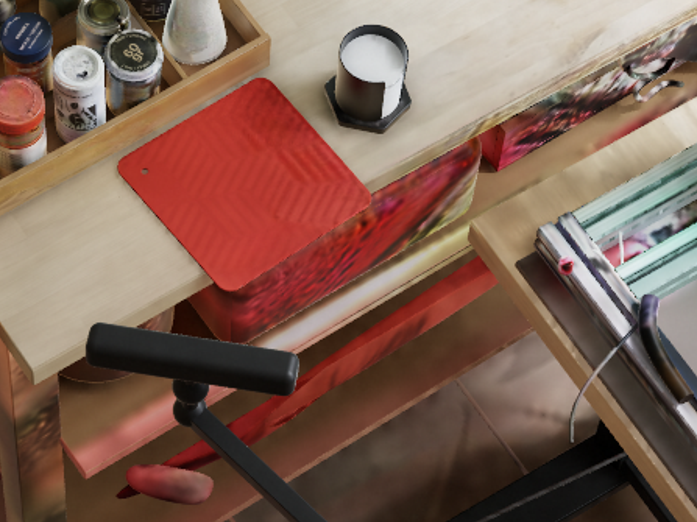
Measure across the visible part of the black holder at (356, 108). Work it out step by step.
Real size: about 10.9 cm
Edges: (367, 24), (367, 132)
Size in the image = 132 - 24 = 108 px
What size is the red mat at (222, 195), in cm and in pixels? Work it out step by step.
Real size: about 18.4 cm
Edges: (169, 230), (319, 134)
Size in the image = sqrt((319 - 169)^2 + (230 - 134)^2) = 178 px
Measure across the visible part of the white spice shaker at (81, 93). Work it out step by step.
Real size: about 4.7 cm
Edges: (54, 95), (104, 93)
Size in the image = sqrt((104 - 54)^2 + (95 - 93)^2) = 50 px
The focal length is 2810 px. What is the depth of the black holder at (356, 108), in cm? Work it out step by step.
Depth = focal length * real size / size in the image = 2810 * 10.9 / 108 = 283.6 cm
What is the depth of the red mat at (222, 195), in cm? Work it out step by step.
Depth = focal length * real size / size in the image = 2810 * 18.4 / 178 = 290.5 cm
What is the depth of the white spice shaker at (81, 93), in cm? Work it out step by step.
Depth = focal length * real size / size in the image = 2810 * 4.7 / 50 = 264.1 cm
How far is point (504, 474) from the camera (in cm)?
362.0
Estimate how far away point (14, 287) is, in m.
2.69
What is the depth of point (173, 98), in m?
2.76
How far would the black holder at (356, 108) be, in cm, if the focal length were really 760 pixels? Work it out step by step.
Depth = focal length * real size / size in the image = 760 * 10.9 / 108 = 76.7 cm
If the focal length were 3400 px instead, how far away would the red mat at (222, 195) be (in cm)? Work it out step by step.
Depth = focal length * real size / size in the image = 3400 * 18.4 / 178 = 351.5 cm
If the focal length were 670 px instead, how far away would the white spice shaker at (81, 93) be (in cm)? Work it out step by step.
Depth = focal length * real size / size in the image = 670 * 4.7 / 50 = 63.0 cm
